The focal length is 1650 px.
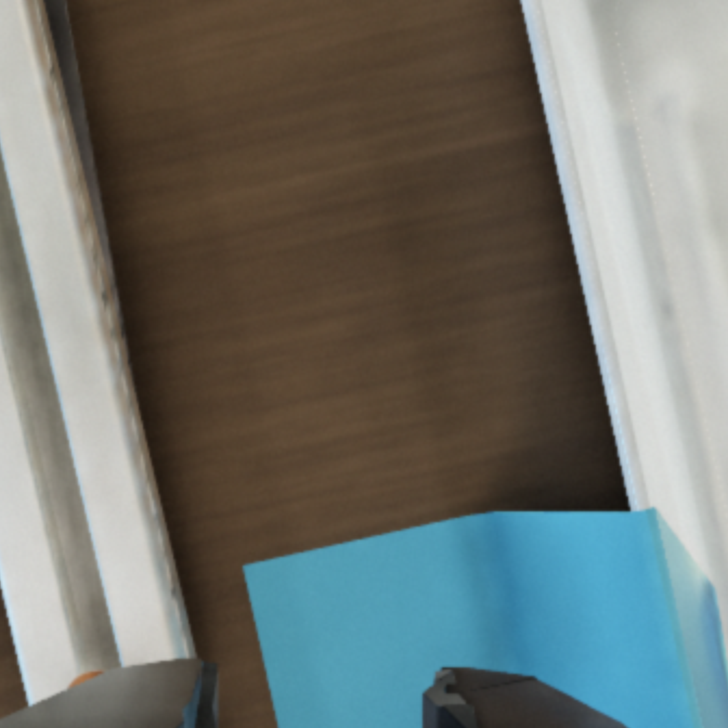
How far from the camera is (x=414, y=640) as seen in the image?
0.737 feet

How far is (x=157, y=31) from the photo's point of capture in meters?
0.23

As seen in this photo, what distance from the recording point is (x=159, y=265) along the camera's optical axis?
225 millimetres

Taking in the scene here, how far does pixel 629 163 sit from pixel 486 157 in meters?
0.02

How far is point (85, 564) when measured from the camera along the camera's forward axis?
20.8cm

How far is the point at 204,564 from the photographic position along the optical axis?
225mm

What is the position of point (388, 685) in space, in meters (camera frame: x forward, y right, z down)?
(0.225, 0.003, 0.044)

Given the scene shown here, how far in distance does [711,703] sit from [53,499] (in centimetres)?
8.5

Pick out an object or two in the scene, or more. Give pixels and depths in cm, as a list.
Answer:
- white aluminium profile bar (16, 397): 20.3 cm

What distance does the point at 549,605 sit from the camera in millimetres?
214

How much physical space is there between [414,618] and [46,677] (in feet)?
0.17

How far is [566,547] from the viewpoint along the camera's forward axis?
0.678ft

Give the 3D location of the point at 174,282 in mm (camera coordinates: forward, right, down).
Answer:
(225, -26, -11)

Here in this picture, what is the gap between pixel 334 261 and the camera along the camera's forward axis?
22.5 cm
